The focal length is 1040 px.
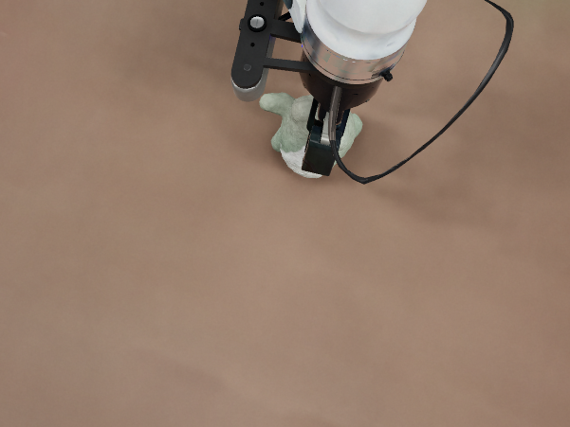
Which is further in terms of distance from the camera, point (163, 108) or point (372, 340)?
point (163, 108)

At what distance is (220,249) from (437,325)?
23.2cm

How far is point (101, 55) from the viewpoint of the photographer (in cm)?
114.7

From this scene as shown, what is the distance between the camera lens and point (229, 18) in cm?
115.8

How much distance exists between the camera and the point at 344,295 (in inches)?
41.06

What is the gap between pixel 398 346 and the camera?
3.356ft

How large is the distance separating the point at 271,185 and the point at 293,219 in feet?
0.146

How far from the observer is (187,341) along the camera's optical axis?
1.033m

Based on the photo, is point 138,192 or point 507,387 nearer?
point 507,387

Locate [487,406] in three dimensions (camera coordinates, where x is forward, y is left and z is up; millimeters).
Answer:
(1000, -196, -186)

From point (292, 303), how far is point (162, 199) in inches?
6.94

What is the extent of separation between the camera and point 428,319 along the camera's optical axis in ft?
3.384

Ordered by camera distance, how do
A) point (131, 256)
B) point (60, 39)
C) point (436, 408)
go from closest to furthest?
point (436, 408) < point (131, 256) < point (60, 39)

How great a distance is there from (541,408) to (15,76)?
653mm

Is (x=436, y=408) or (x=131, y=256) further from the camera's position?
(x=131, y=256)

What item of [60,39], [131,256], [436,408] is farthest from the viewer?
[60,39]

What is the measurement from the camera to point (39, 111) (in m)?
1.127

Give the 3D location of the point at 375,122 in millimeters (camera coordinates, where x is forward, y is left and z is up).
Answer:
(1107, -96, 97)

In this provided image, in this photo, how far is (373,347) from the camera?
1.024 meters

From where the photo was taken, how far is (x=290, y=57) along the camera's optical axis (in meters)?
1.138

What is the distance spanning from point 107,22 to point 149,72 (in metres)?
0.080

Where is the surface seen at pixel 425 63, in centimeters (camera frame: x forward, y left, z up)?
(112.9, -15.3, 16.3)

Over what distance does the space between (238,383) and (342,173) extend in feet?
0.801
